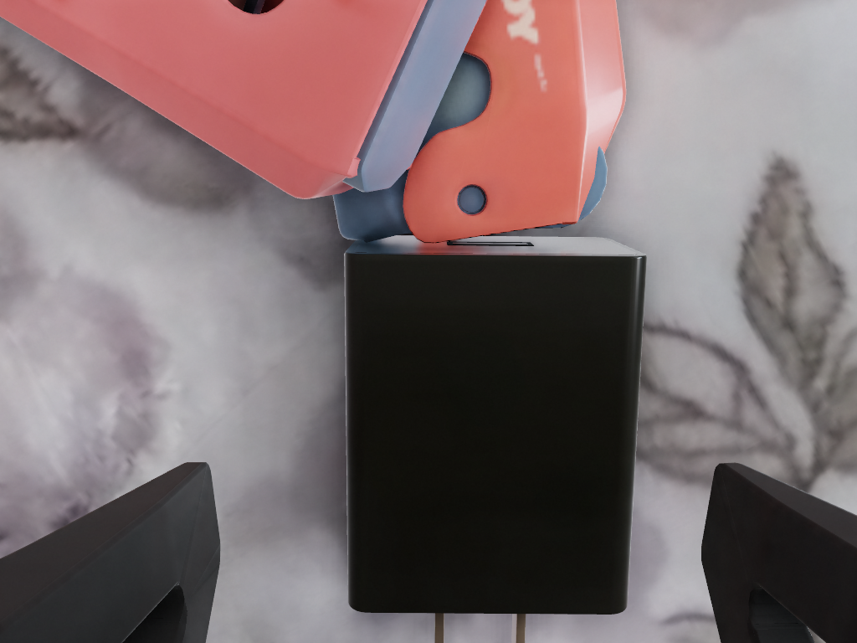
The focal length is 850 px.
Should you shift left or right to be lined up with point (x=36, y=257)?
Confirmed: left.

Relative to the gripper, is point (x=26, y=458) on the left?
Yes.

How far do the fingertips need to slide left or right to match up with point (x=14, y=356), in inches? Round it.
3 inches to the left, roughly.

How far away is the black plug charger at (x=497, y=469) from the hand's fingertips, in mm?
It's 16 millimetres.

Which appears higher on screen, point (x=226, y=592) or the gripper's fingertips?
The gripper's fingertips are higher in the image.

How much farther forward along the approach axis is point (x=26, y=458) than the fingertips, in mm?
41 millimetres forward.

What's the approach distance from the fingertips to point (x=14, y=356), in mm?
45 millimetres or so.

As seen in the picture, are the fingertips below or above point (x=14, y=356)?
The fingertips appear below point (x=14, y=356) in the picture.

